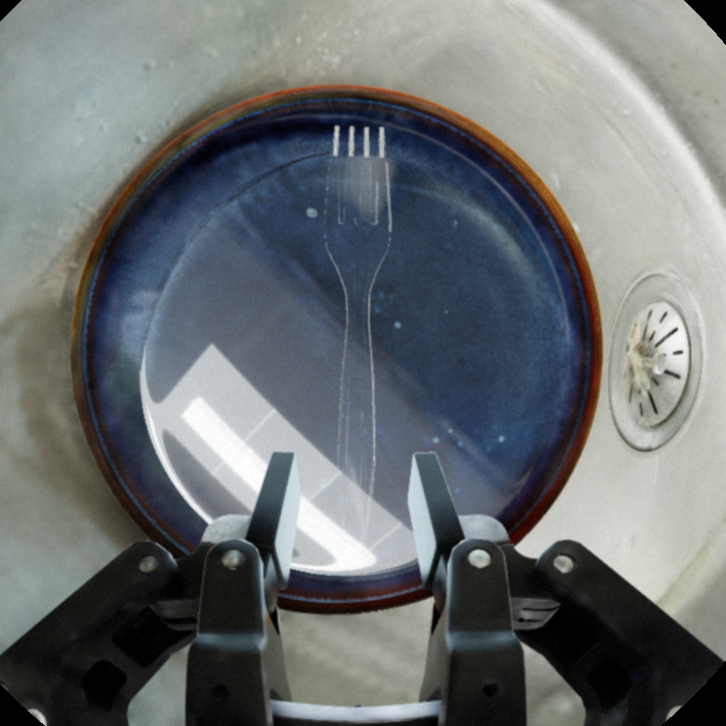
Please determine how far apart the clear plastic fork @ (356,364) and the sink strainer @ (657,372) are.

8.0in

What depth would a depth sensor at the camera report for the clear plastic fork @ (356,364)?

4.4in

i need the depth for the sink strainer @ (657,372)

6.3in

